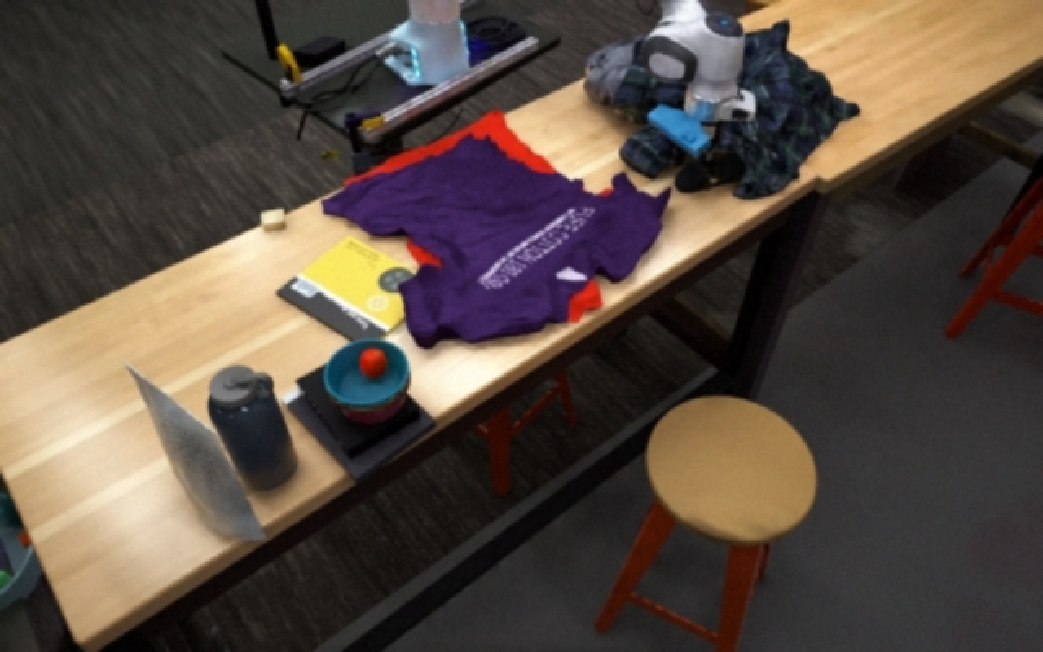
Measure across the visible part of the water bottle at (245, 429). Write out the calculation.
Physical span ≈ 8.6 cm
Edge pixels: (220, 438), (283, 417)
Span in the image = √((283 − 220)² + (438 − 417)²) = 66 px
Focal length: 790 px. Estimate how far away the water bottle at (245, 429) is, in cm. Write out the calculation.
Depth = focal length × physical span ÷ span in the image = 790 × 8.6 ÷ 66 = 102.9 cm
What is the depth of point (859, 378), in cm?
255.3
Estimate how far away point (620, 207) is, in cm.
150.9
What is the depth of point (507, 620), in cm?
204.8
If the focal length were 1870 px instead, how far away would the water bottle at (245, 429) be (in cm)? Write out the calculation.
Depth = focal length × physical span ÷ span in the image = 1870 × 8.6 ÷ 66 = 243.7 cm
